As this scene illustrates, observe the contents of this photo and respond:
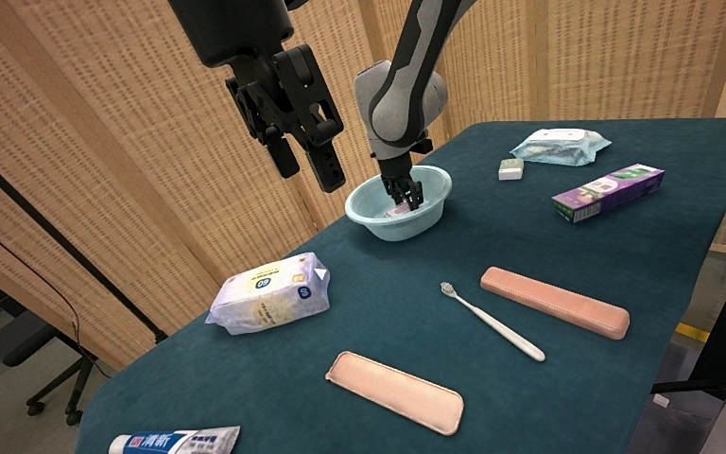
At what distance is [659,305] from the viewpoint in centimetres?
39.7

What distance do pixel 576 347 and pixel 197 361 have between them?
2.092 feet

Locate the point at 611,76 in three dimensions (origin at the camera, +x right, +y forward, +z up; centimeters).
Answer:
(89.9, 108.1, 54.6)

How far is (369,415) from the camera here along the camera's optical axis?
1.308 ft

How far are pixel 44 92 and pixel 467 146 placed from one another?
4.285 feet

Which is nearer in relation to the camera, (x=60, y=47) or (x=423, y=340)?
(x=423, y=340)

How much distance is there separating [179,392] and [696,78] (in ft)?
5.419

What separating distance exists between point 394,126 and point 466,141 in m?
0.654

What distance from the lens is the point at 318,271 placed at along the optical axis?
59.6 centimetres

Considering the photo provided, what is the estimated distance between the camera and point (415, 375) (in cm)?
42.4

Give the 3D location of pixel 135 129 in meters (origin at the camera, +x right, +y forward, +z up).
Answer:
(-0.775, 1.017, 0.333)

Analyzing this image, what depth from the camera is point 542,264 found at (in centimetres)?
51.2

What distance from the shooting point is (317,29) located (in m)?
1.075

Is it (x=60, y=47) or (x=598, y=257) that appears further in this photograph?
(x=60, y=47)

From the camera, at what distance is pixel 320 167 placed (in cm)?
23.6

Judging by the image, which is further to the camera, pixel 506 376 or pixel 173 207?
pixel 173 207

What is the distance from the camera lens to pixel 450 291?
510 millimetres

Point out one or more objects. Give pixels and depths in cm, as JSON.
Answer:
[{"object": "light blue wet wipes pack", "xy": [562, 148], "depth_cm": 72.3}, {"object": "black light stand", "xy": [95, 272], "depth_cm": 94.9}, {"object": "light purple tissue pack", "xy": [273, 305], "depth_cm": 55.8}, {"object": "pink toothbrush case", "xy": [519, 287], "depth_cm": 47.0}, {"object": "purple toothpaste box", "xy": [582, 202], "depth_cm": 55.1}]
